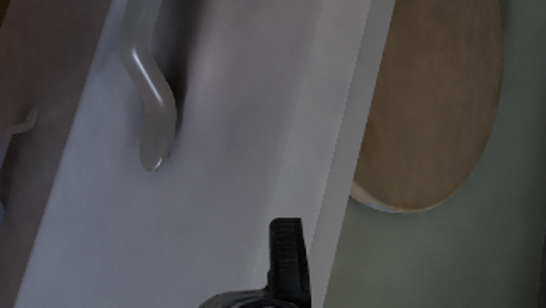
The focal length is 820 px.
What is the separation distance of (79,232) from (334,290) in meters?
0.156

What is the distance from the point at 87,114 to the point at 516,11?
321 millimetres

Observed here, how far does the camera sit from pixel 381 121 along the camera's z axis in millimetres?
405

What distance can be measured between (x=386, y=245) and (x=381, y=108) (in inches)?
2.95

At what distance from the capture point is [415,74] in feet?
1.395

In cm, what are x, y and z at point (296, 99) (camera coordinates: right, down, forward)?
(0.7, -1.5, 23.4)

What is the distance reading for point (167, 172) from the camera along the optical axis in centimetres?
26.2

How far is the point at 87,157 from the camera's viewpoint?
29.7 cm

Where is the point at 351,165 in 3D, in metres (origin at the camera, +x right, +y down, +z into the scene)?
(0.022, 0.003, 0.232)

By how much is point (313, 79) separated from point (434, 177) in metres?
0.220

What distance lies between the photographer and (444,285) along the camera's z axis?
1.538 feet

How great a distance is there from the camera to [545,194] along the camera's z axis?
0.555 meters

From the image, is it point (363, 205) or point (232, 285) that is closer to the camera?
point (232, 285)

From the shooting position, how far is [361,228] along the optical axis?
0.414 m

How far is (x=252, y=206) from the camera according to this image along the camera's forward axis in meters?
0.230

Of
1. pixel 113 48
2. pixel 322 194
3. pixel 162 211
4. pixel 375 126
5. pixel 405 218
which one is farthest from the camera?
pixel 405 218

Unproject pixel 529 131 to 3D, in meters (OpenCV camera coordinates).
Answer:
(0.168, -0.014, 0.539)

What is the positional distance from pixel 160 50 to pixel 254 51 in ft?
0.161

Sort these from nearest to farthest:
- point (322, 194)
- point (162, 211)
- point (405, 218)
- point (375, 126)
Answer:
point (322, 194), point (162, 211), point (375, 126), point (405, 218)

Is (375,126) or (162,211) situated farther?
(375,126)

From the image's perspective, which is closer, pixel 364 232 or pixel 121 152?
pixel 121 152

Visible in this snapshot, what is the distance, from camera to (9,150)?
2.668ft
